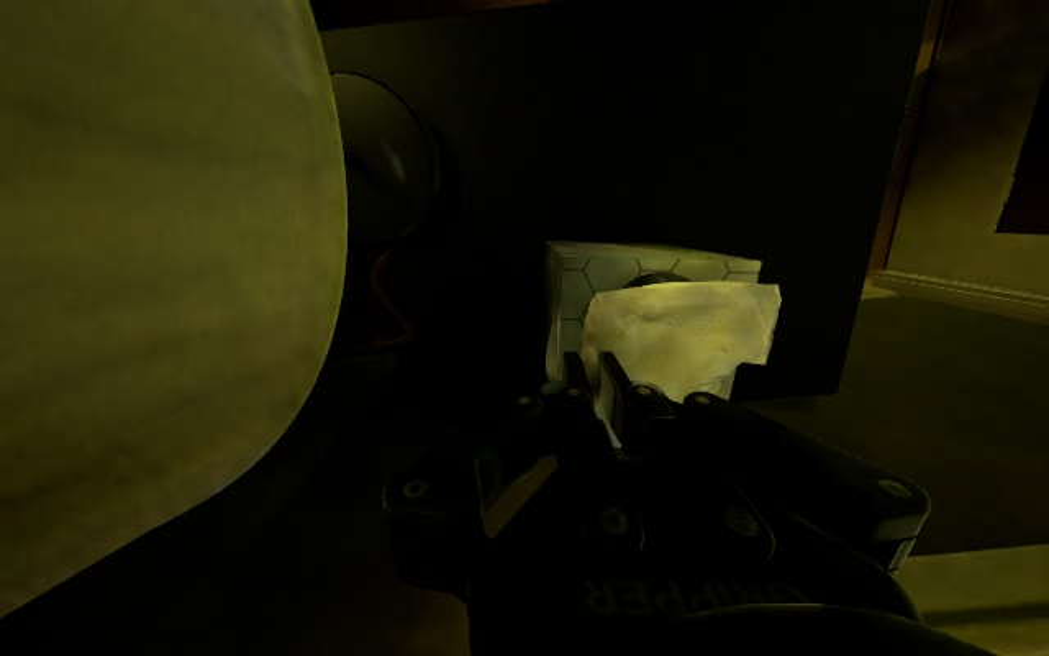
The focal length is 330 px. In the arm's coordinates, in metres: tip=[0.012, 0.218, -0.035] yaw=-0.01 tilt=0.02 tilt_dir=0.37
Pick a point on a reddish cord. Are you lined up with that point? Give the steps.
Reddish cord: pixel (402, 340)
Going straight down, the gripper lands at: (575, 344)
Offset right in the picture ≈ -0.149 m
Offset up in the picture ≈ -0.044 m
Picture right, in the arm's axes = (cos(yaw), sin(yaw)) = (cos(-0.01), sin(-0.01)) = (1.000, -0.010)
Picture up, in the arm's axes = (-sin(yaw), cos(yaw)) = (0.010, 1.000)
Move = offset right · picture right + offset up · picture up = -0.149 · (1.000, -0.010) + (-0.044) · (0.010, 1.000) = (-0.149, -0.043) m
Target = tip + move = (0.012, 0.218) + (-0.149, -0.043) = (-0.137, 0.175) m
Length of the move = √((-0.149)² + (-0.043)²) = 0.155 m
Lined up (within 0.02 m)? 0.155 ≥ 0.02, so no
